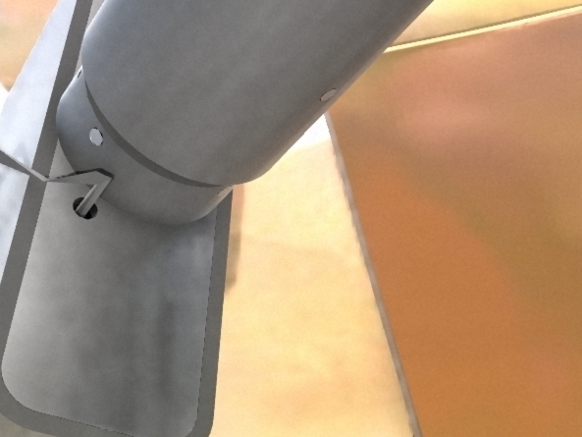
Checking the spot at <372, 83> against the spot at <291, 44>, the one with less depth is the spot at <291, 44>.
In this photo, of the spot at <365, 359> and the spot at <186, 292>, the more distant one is the spot at <365, 359>.
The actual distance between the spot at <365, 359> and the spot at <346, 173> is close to 3 inches.
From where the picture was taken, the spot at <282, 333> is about 13 inches away.
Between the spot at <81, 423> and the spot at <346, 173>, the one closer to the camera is the spot at <81, 423>.
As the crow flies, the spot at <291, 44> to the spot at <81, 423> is 3 inches.
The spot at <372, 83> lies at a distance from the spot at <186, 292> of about 8 inches.
